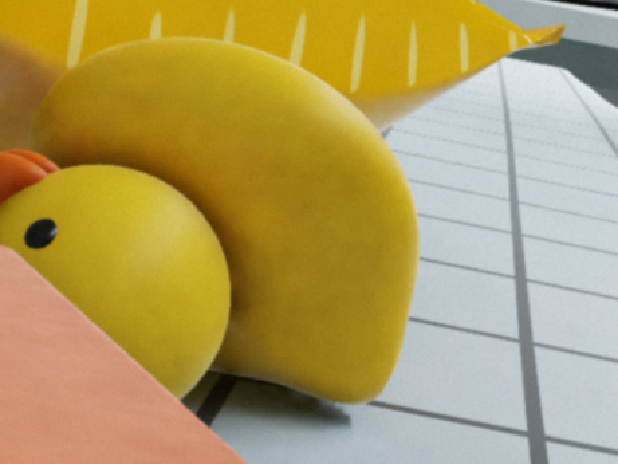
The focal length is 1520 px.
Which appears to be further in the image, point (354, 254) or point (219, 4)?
point (219, 4)

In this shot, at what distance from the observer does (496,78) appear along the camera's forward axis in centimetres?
77.3

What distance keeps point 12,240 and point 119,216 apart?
0.011 metres

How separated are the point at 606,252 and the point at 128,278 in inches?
7.66

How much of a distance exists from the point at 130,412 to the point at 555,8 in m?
1.395

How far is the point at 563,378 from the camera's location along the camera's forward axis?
8.71 inches

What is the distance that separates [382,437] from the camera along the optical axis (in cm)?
18.1

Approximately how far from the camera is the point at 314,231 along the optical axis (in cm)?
16.9

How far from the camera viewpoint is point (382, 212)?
6.69 inches

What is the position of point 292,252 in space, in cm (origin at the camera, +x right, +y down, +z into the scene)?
(-0.2, 0.2, 17.0)

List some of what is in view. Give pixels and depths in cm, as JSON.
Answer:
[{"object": "yellow rubber duck", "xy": [184, 263], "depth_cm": 15.7}]

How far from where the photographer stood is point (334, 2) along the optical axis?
0.272m

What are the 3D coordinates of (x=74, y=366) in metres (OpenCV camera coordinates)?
(-0.011, 0.006, 0.071)

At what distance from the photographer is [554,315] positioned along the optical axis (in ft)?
0.854

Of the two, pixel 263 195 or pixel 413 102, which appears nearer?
pixel 263 195

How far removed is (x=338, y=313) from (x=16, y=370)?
0.353 feet

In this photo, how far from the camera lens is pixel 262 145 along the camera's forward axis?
165mm

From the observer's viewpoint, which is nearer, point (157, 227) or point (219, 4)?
point (157, 227)
